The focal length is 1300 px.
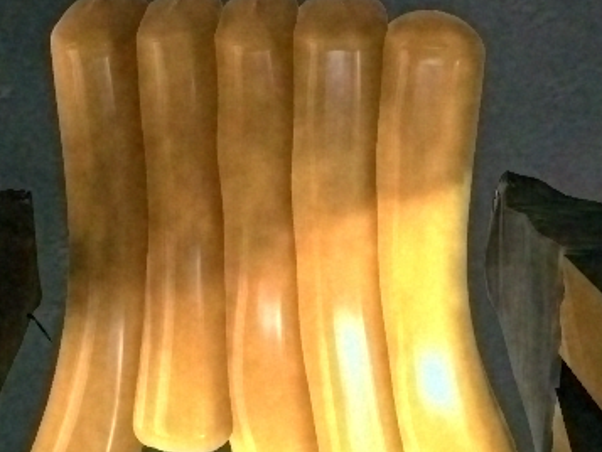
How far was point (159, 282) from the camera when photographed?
0.14m

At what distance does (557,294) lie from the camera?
0.377 feet

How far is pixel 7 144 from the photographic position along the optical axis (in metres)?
0.22

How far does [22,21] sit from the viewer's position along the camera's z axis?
0.681 feet

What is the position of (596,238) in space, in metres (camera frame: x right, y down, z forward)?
(0.026, 0.001, 0.114)

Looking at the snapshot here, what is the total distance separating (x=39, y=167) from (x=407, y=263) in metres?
0.10

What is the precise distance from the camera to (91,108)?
0.412 ft

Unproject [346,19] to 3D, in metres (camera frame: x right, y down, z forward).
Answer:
(0.004, -0.020, 0.123)

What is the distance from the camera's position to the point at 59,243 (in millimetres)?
223

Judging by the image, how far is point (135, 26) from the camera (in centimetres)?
12.5

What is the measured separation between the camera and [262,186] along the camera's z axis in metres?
0.13

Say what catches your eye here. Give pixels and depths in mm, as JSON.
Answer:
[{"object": "yellow fries", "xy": [343, 221], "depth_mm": 131}]
